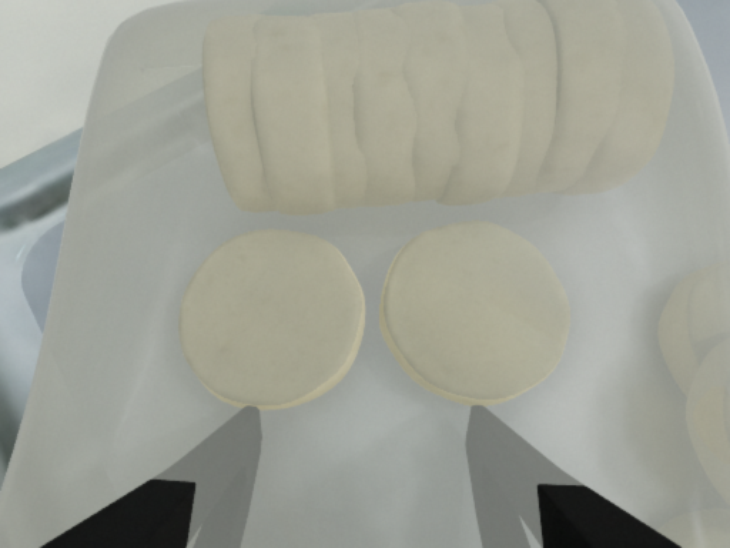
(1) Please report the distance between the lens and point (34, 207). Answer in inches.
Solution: roughly 5.4 inches
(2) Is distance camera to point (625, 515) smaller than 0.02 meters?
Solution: no
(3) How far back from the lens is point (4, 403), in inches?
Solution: roughly 4.4 inches
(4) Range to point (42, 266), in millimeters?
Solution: roughly 135 millimeters
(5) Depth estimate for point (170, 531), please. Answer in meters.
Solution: roughly 0.062 meters
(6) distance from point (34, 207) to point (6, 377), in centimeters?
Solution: roughly 5.8 centimeters
